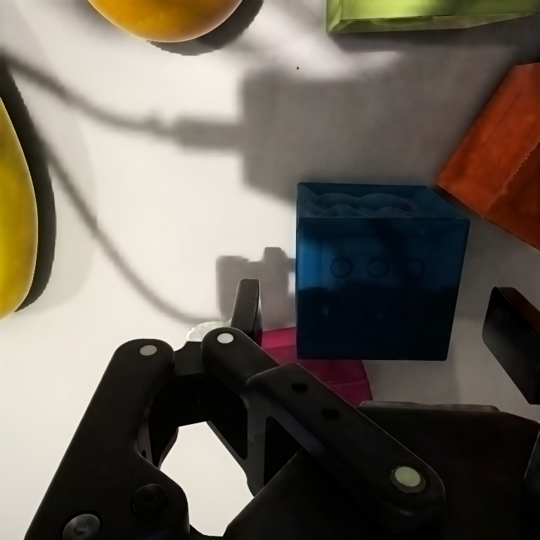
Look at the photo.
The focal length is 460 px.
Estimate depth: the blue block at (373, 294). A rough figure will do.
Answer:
approximately 16 cm
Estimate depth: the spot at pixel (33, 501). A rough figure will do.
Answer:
approximately 28 cm
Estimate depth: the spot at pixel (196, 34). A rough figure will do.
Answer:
approximately 15 cm
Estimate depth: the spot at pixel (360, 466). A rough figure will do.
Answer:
approximately 8 cm
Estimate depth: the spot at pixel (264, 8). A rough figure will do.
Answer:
approximately 17 cm
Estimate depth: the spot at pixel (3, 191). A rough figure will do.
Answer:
approximately 17 cm
